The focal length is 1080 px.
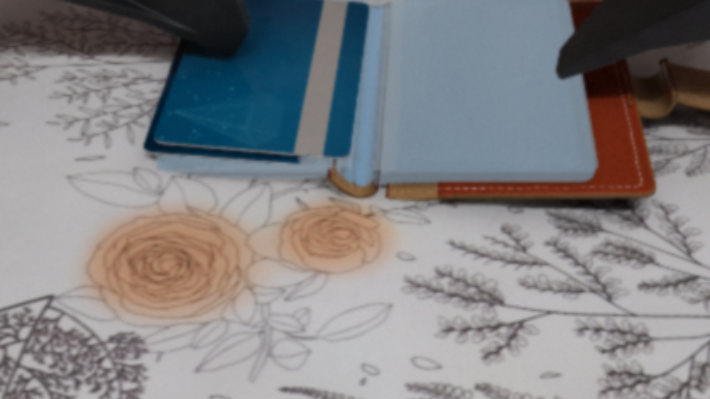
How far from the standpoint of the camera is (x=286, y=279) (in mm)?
269

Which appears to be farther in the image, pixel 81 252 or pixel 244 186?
pixel 244 186

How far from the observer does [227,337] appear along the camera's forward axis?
0.829 ft

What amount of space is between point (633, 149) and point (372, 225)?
79 millimetres

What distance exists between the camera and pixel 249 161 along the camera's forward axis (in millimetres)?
298

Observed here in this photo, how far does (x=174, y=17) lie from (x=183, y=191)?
2.22 inches

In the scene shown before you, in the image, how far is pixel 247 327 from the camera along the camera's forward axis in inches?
10.06

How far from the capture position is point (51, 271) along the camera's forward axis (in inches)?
10.47

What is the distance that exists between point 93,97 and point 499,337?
144 millimetres

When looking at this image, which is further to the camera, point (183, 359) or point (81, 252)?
point (81, 252)

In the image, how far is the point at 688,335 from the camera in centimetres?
26.2

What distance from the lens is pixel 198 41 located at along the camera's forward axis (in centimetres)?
32.3

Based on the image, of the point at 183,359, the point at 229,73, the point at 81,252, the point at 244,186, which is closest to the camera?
the point at 183,359

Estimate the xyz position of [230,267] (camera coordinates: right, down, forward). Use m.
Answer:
(-0.031, 0.017, 0.271)

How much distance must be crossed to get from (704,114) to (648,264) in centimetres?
8.0

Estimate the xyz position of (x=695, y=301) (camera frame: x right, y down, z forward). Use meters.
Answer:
(0.087, 0.026, 0.272)

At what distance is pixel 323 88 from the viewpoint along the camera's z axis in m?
0.322
